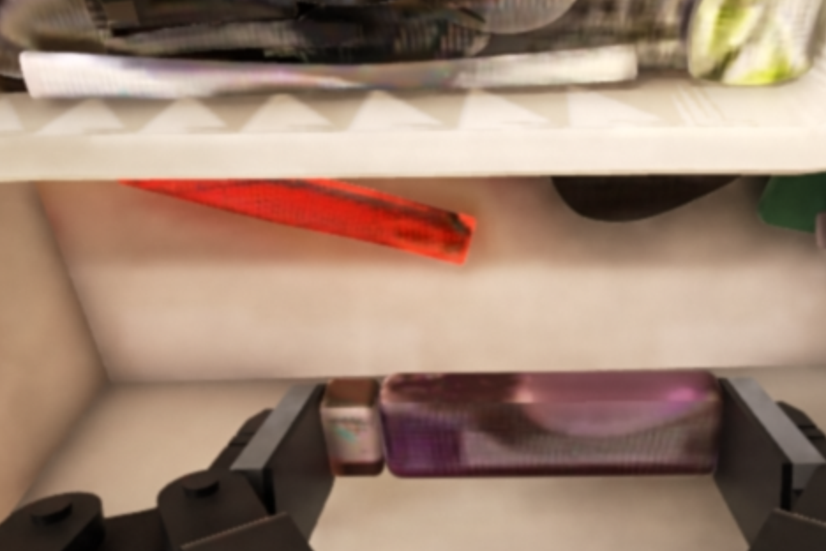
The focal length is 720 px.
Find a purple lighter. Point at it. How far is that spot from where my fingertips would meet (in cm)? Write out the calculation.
Where the fingertips would meet: at (520, 420), depth ~ 14.8 cm
Purple lighter: at (514, 445), depth ~ 13.9 cm
Ahead = object depth - fingertip depth = 13.9 - 14.8 = -0.9 cm
Right of the fingertips ~ -0.2 cm
Down from the fingertips ~ 0.2 cm
Straight-line distance = sqrt(ahead**2 + right**2 + down**2) = sqrt((-0.9)**2 + (-0.2)**2 + 0.2**2) = 0.9 cm
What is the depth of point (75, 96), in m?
0.15
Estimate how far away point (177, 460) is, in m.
0.19
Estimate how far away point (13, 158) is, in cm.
13.8
